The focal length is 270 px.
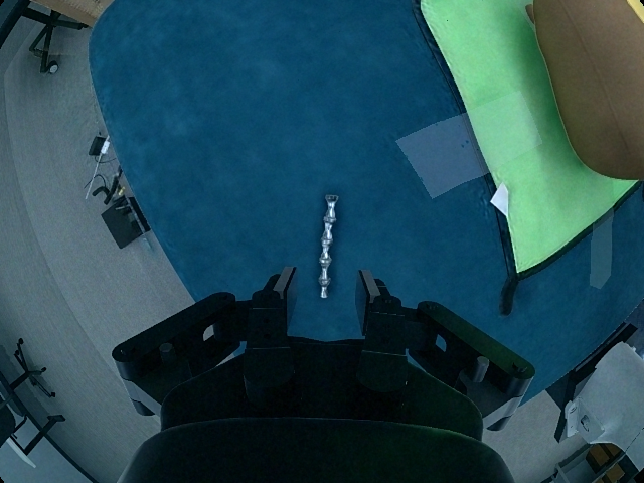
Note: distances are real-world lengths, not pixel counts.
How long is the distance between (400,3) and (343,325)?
29.3cm

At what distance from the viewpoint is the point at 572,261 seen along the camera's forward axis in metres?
0.22

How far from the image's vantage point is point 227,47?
182mm

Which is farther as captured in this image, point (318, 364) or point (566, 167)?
point (566, 167)

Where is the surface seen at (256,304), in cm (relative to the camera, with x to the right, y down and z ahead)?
(-2.6, 2.5, 10.5)

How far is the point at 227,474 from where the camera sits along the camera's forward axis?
0.062 ft

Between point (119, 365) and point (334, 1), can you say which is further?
point (334, 1)

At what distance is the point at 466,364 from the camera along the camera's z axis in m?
0.08

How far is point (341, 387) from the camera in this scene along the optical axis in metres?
0.06

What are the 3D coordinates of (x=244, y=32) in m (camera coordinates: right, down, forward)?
(-0.066, -0.176, 0.178)

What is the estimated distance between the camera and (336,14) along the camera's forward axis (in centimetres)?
17.3

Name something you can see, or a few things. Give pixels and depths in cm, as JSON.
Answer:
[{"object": "black box", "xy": [128, 218], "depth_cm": 93.8}]

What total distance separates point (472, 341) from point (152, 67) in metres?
0.30

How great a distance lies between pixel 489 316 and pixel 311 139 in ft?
0.78

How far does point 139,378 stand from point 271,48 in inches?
9.11

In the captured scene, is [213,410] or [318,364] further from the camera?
[318,364]

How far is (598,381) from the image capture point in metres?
0.22

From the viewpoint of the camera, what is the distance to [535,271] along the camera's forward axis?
0.22 metres
